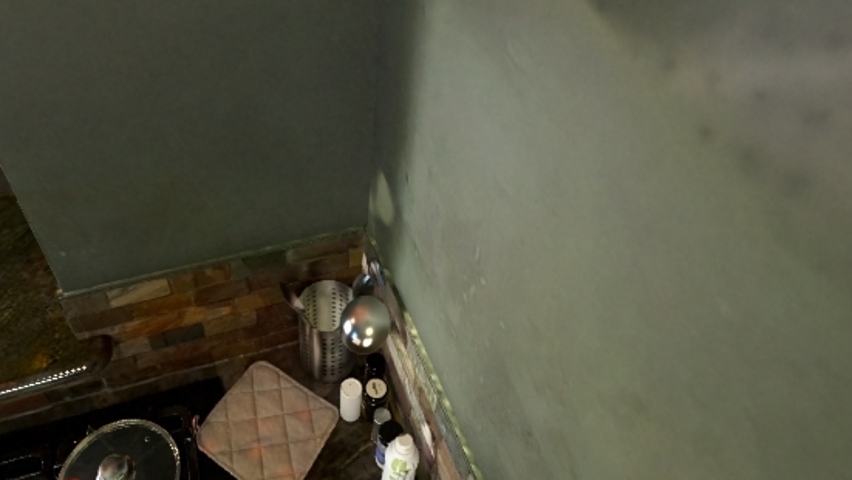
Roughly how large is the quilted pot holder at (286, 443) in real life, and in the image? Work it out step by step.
Actual size ~ 19.7 cm
Opposite edges: (231, 473), (294, 379)
Size in pixels = sqrt((294 - 231)**2 + (473 - 379)**2) = 113 px
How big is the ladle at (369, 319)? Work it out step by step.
Actual size ~ 8.8 cm
Opposite edges: (345, 345), (384, 305)
Size in pixels = sqrt((384 - 345)**2 + (345 - 305)**2) = 56 px
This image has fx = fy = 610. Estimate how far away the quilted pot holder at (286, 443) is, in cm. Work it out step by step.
Depth = focal length * actual size / size in pixels = 610 * 19.7 / 113 = 106.3 cm
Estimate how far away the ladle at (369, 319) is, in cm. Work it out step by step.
Depth = focal length * actual size / size in pixels = 610 * 8.8 / 56 = 95.9 cm
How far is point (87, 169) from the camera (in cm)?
83.4
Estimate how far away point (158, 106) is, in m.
0.804
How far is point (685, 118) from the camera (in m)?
0.350
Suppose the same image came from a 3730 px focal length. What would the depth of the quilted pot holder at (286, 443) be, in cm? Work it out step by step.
Depth = focal length * actual size / size in pixels = 3730 * 19.7 / 113 = 650.3 cm
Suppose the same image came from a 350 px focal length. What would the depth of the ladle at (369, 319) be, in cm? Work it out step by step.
Depth = focal length * actual size / size in pixels = 350 * 8.8 / 56 = 55.0 cm
